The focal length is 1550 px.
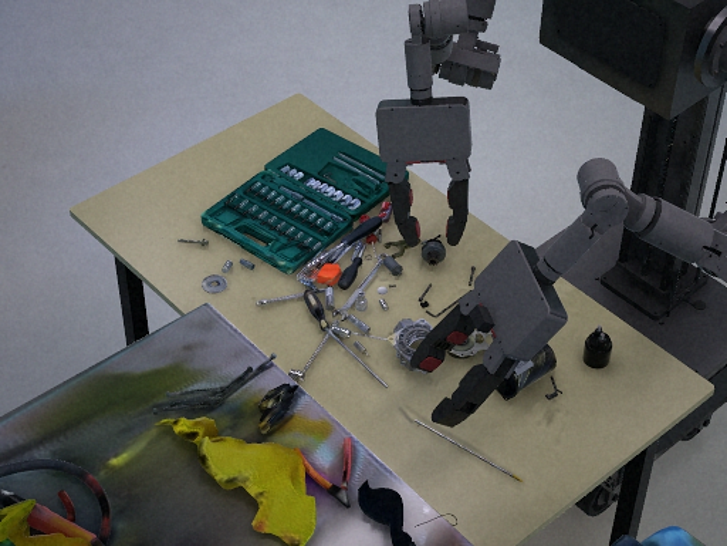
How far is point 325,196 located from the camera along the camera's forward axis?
3204 mm

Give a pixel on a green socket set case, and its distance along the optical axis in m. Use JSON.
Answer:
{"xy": [301, 154], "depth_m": 3.302}

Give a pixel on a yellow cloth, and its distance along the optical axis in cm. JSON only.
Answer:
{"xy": [284, 481], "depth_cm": 261.1}

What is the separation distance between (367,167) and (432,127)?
0.374 metres

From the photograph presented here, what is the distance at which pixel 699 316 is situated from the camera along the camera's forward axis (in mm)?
3439

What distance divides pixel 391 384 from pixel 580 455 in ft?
1.223

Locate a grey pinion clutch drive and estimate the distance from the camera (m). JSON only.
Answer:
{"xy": [432, 256], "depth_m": 3.066}

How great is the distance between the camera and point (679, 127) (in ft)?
10.442

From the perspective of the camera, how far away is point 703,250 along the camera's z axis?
2.479 m

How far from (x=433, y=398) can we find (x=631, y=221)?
1.892 ft

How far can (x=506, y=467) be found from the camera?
2.732 meters

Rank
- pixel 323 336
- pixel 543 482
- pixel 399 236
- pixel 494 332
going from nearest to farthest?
pixel 494 332, pixel 543 482, pixel 323 336, pixel 399 236

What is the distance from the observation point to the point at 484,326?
8.226 feet

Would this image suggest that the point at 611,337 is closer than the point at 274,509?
No

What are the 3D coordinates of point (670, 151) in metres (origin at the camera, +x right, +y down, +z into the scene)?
(0.638, -0.252, 3.210)

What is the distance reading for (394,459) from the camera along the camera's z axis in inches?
107.89

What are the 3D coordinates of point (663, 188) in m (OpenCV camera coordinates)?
(0.637, -0.179, 3.280)

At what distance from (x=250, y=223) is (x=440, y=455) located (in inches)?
26.89

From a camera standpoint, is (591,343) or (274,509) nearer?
(274,509)

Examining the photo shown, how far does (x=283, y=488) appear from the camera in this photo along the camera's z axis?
260.2 centimetres
